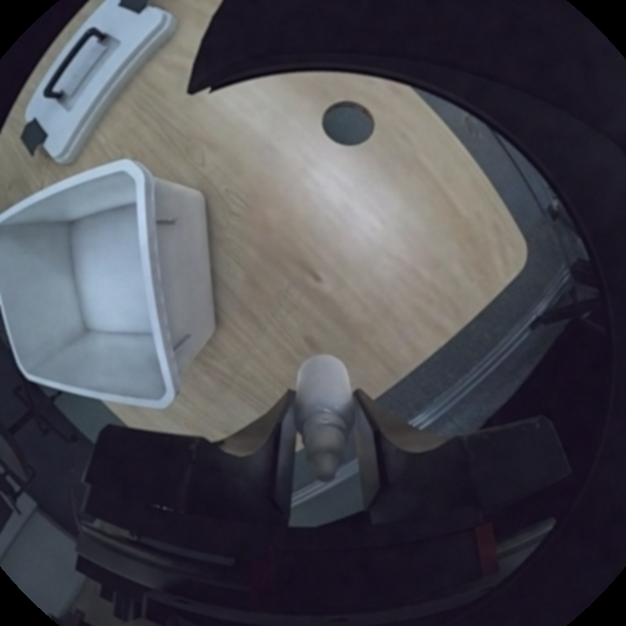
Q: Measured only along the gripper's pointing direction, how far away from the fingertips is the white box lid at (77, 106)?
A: About 222 mm.
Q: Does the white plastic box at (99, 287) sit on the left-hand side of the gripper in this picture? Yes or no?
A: Yes.
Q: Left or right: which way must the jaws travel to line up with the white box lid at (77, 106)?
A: Left.
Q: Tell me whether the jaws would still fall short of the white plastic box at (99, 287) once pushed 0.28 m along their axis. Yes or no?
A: No.
